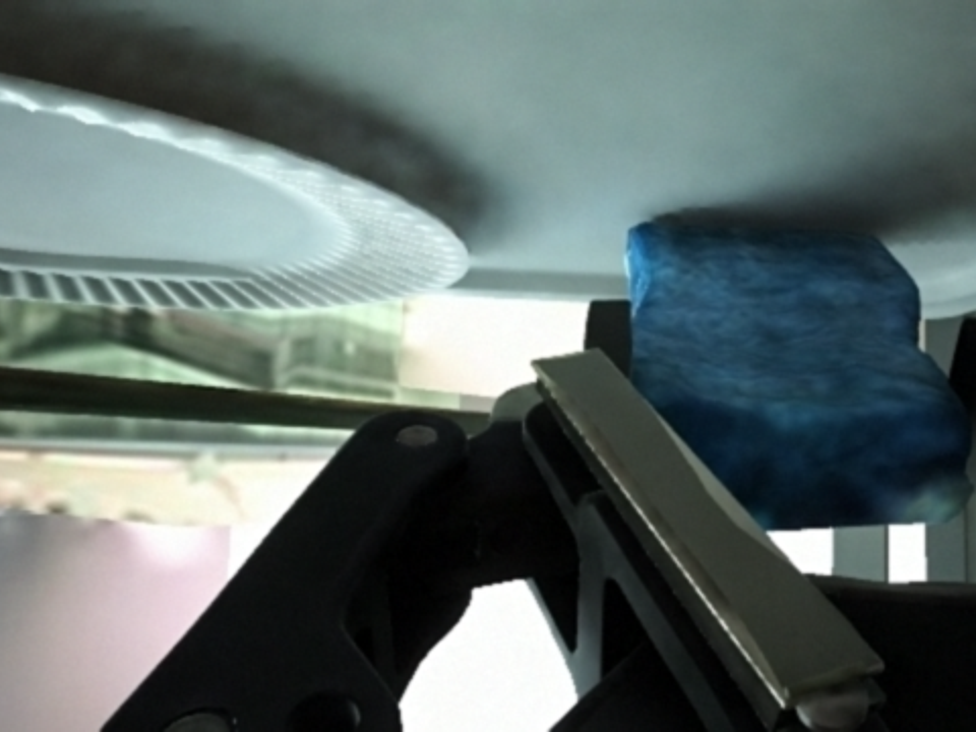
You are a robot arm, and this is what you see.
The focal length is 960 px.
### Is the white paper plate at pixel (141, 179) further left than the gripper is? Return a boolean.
true

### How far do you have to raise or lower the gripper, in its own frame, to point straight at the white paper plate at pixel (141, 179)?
up 1.6 cm

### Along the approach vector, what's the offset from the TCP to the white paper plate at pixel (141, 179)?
4.7 cm

